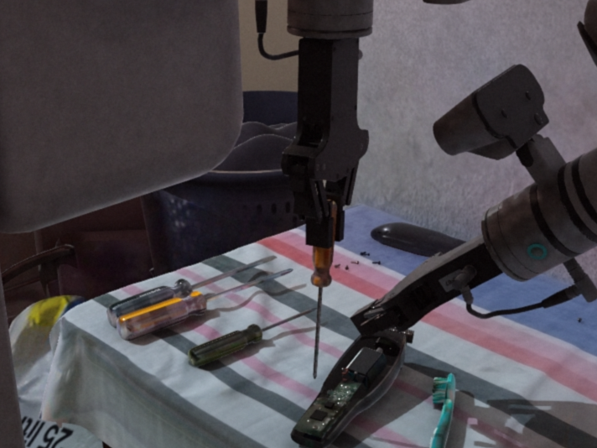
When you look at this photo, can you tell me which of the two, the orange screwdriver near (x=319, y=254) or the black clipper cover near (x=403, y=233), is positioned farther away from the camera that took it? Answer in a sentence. The farther one is the black clipper cover.
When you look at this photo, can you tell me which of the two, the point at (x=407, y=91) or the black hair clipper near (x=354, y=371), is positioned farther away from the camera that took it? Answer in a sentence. The farther one is the point at (x=407, y=91).
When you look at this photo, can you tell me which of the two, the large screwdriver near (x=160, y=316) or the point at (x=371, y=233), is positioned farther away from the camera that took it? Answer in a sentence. The farther one is the point at (x=371, y=233).
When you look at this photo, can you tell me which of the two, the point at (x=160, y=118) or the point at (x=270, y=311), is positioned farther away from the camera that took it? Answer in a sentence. The farther one is the point at (x=270, y=311).
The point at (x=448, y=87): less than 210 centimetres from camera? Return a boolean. True
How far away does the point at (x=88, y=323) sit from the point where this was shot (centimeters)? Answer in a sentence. I'd estimate 102.0 centimetres.
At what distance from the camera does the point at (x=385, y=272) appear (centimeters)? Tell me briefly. 110.5 centimetres.
